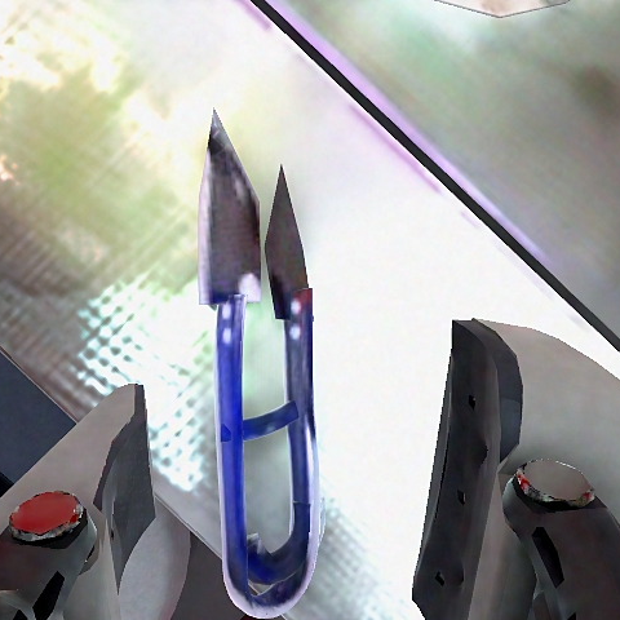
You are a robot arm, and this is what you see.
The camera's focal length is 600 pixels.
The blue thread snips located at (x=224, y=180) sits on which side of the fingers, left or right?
left
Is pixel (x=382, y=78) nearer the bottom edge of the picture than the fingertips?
no
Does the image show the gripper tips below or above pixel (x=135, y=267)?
below
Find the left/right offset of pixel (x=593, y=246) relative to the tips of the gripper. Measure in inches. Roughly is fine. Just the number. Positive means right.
3
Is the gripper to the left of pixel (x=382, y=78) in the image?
yes
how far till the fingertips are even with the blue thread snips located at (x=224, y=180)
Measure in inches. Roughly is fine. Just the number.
2
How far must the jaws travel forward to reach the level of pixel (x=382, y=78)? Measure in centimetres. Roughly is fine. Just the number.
7
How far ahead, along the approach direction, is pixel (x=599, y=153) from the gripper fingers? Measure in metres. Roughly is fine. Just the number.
0.07
